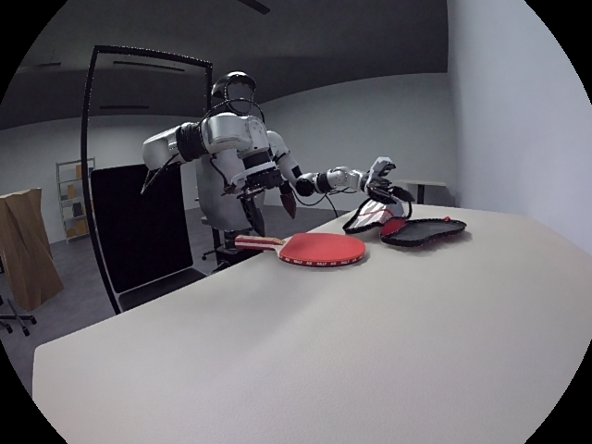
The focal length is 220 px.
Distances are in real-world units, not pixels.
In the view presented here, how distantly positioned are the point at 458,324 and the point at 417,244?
0.21m

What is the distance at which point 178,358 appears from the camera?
150 millimetres

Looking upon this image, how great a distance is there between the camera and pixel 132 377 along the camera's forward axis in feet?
0.38

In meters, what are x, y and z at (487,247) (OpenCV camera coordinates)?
(0.412, 0.055, 0.344)

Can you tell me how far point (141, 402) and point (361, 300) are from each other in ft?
0.81

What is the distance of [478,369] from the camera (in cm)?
10.6

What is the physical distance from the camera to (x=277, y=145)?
67.8 cm

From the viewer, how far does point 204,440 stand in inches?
3.12

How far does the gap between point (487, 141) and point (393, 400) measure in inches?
80.47

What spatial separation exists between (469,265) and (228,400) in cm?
38.4

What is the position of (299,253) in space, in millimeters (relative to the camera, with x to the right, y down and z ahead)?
(5, 52, 357)

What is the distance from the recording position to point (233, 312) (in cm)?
22.9

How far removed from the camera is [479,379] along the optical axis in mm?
96

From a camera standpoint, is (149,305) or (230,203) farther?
(230,203)

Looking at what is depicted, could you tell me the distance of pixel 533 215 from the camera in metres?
0.54

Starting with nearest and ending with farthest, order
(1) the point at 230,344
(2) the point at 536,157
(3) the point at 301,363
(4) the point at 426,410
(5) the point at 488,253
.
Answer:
(4) the point at 426,410 → (3) the point at 301,363 → (1) the point at 230,344 → (5) the point at 488,253 → (2) the point at 536,157

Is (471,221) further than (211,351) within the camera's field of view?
Yes

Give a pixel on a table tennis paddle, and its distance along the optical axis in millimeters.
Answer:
(296,250), 374 millimeters
